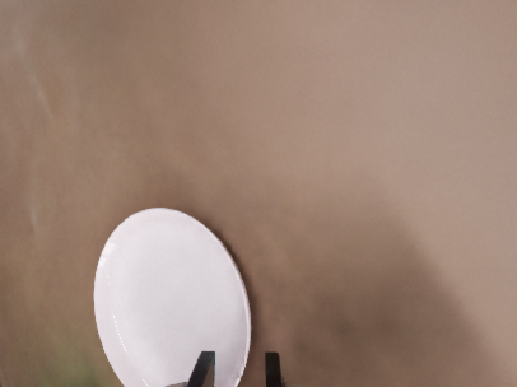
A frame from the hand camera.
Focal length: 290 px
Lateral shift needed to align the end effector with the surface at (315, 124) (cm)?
Around 4.9 cm right.
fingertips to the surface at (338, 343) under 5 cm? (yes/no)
No.
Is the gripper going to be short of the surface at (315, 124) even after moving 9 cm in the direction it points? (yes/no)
No.
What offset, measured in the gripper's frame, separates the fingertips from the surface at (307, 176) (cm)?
The surface at (307, 176) is 4.4 cm right, 11.3 cm up and 6.1 cm forward.
